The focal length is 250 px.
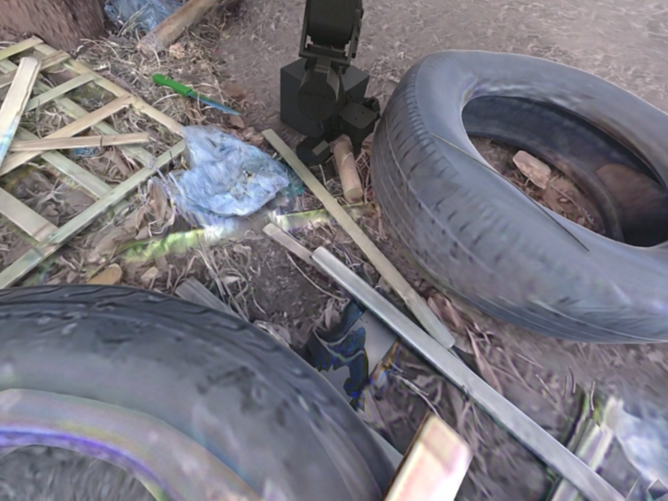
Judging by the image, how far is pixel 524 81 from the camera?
0.543 meters

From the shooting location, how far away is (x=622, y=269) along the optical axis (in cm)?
29.3

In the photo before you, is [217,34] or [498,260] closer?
[498,260]

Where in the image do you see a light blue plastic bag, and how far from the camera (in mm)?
(227, 180), 450 mm

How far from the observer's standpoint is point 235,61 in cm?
64.7

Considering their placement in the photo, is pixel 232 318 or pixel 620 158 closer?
pixel 232 318

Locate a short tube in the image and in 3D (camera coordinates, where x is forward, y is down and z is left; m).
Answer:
[356, 189], at (0.496, -0.124, -0.039)

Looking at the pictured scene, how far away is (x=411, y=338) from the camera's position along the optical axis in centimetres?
37.8

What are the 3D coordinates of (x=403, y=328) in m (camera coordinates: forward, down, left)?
(0.381, 0.114, -0.099)

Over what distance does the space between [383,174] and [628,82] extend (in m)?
0.879

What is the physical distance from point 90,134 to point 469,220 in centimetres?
67.2

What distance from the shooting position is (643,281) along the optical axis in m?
0.292

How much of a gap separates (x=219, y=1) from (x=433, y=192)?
0.880 m

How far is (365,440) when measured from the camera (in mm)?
173

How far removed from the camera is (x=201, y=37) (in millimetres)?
686

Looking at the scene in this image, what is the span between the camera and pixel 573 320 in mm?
329

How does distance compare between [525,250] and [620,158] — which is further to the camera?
[620,158]

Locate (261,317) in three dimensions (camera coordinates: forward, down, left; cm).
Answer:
(37.3, 10.0, 11.3)

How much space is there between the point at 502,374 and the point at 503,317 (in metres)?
0.088

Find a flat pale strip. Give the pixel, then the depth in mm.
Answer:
(526,430), 360 mm
